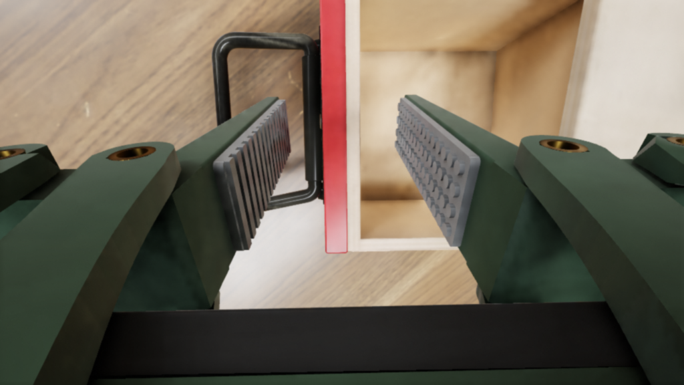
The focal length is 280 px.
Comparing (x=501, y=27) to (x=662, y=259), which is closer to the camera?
(x=662, y=259)

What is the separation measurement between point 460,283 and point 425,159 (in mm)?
211

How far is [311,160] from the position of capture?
15.3 centimetres

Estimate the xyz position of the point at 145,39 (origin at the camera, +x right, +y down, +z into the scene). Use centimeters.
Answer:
(-12.6, -9.8, 17.7)

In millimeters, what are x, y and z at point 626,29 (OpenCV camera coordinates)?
(98, -56, 96)

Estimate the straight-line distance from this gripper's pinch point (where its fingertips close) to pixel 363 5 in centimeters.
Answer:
5.9

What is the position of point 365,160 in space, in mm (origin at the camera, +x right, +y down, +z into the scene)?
(17, -23, 198)

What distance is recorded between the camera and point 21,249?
22 millimetres

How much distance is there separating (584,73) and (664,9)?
0.034m

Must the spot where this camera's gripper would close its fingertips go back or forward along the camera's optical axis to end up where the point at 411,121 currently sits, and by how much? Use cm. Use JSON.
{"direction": "back", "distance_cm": 2.5}

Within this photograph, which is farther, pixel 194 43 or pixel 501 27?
pixel 194 43

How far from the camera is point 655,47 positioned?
0.323 ft

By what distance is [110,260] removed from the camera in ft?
0.074

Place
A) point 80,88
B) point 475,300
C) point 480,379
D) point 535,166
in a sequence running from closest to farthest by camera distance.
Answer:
point 480,379, point 535,166, point 80,88, point 475,300

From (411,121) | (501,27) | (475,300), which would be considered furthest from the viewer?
(475,300)

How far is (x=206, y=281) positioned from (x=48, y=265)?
0.031m

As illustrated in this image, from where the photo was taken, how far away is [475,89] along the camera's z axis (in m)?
0.192

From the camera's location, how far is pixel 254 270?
0.214m

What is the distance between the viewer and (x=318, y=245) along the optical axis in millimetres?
220

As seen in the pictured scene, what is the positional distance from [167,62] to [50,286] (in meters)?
0.210

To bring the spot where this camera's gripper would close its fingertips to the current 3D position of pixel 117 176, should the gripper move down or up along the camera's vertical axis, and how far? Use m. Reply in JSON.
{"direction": "down", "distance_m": 0.026}

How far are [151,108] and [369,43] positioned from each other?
149 mm

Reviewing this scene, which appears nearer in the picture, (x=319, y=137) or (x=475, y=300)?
(x=319, y=137)

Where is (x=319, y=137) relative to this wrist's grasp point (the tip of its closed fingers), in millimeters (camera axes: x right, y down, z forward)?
(-12, -2, 36)

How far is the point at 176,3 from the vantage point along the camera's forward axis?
0.177 metres

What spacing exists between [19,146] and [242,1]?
0.184m

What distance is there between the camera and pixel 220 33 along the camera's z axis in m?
0.184
